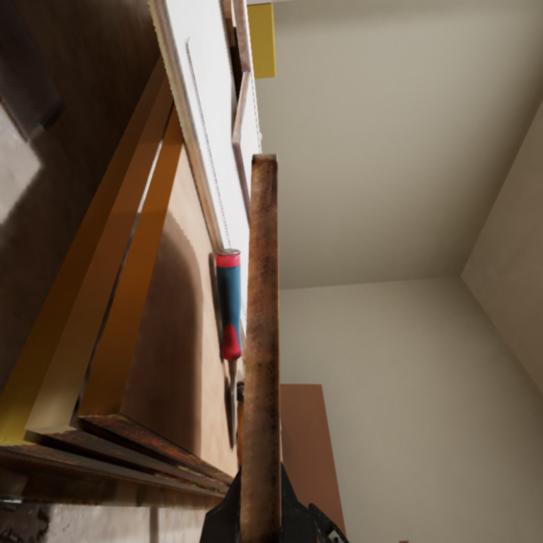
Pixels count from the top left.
Distance from the fingertips to the chisel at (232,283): 0.231 m.
